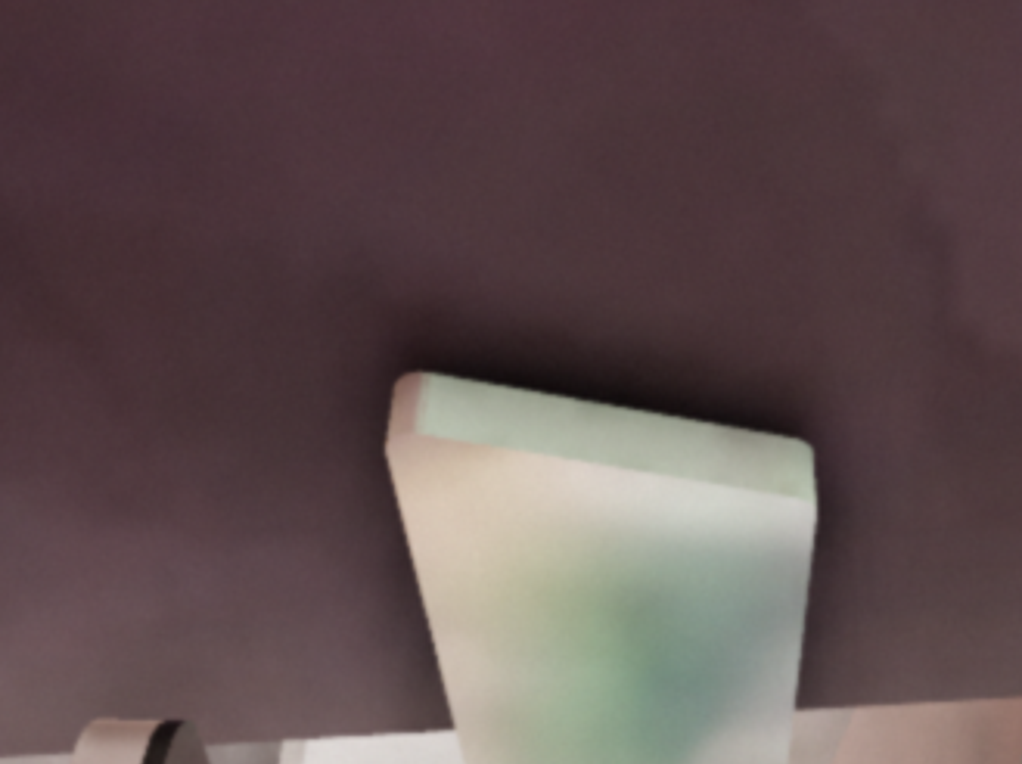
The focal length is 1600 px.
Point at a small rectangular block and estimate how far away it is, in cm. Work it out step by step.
Pixel: (557, 625)
Opposite edges: (422, 590), (803, 632)
Apparent span = √((803 − 422)² + (632 − 590)²) = 383 px
Real span ≈ 3.0 cm
Distance = focal length × real span ÷ apparent span = 1600 × 3.0 ÷ 383 = 12.5 cm
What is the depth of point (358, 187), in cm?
10.0
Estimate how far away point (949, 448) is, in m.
0.12
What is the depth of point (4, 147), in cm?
9.7
